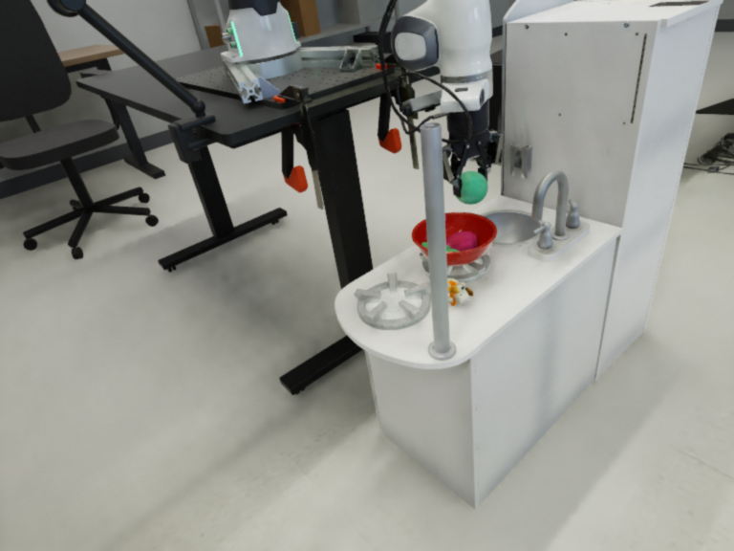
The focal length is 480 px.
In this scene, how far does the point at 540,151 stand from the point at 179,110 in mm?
793

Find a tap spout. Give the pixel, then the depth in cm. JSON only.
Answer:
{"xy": [561, 196], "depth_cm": 91.2}

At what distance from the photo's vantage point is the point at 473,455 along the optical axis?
2.945ft

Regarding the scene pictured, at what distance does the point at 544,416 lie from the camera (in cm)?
107.8

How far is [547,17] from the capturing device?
963 mm

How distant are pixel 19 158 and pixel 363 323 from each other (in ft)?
6.307

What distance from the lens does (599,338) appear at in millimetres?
1152

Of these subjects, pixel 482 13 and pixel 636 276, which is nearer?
pixel 482 13

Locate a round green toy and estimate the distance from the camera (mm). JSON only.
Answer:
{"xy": [472, 183], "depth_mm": 915}

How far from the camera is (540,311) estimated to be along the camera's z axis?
0.881m

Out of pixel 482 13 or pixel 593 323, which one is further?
pixel 593 323

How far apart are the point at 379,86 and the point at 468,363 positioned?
0.603 metres

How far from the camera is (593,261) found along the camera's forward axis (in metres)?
0.971

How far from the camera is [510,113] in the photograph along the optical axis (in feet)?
3.493

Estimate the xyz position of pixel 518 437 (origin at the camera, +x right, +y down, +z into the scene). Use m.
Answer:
(0.318, 0.340, 1.017)

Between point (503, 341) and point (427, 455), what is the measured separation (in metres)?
0.368

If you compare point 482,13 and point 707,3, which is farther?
point 707,3

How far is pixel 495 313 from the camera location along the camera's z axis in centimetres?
81.9

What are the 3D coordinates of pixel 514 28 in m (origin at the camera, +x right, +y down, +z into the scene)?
(0.296, -0.495, 0.970)
